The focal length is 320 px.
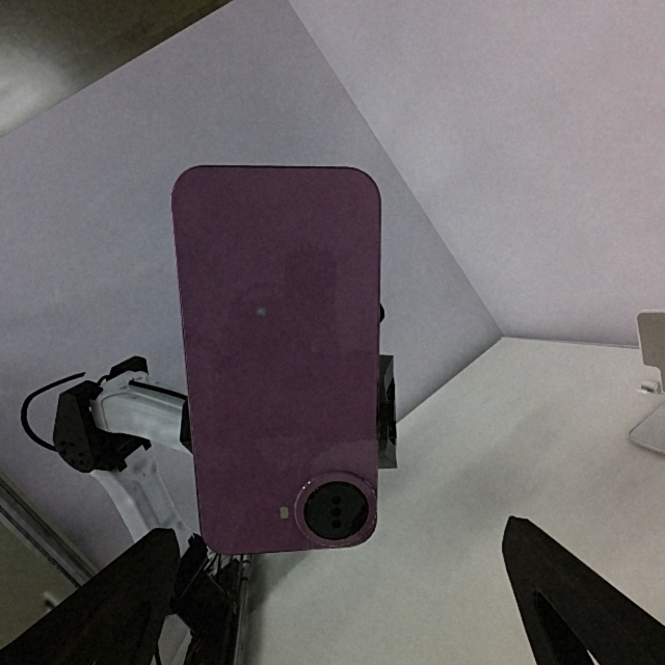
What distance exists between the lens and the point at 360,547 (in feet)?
1.617

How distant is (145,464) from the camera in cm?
43.4

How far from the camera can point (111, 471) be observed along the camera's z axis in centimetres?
39.6

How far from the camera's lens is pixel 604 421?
0.416 metres

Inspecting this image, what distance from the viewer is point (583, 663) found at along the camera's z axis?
0.225 feet

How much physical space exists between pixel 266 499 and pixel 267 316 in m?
0.072

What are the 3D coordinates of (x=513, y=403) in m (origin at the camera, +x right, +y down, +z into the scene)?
(0.314, 0.123, 0.552)

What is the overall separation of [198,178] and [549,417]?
0.555 meters

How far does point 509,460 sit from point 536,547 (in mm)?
453

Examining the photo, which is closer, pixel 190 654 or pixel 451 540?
pixel 451 540

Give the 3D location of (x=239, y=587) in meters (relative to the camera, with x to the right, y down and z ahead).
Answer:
(-0.167, 0.458, 0.571)

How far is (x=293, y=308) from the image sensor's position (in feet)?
0.371

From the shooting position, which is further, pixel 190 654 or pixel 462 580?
pixel 190 654

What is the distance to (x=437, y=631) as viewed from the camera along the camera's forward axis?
330 millimetres

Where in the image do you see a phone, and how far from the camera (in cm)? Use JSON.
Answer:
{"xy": [282, 407], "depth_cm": 11.9}

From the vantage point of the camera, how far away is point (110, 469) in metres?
0.387

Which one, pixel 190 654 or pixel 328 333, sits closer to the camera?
pixel 328 333

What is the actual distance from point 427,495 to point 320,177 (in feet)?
1.703
